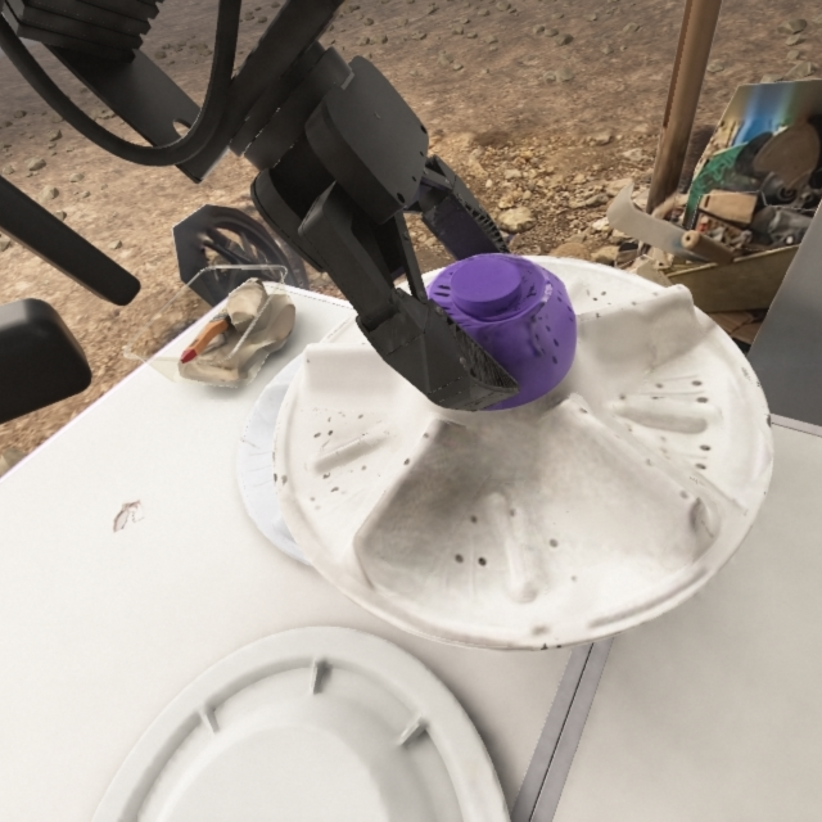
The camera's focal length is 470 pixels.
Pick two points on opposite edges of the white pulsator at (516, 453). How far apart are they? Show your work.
Real size ~ 30.1 cm
Edges: (273, 440), (771, 467)
Size in pixels = sqrt((771 - 273)**2 + (467 - 440)**2) = 499 px
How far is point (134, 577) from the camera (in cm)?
40.9
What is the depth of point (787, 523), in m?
0.345
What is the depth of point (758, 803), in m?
0.255
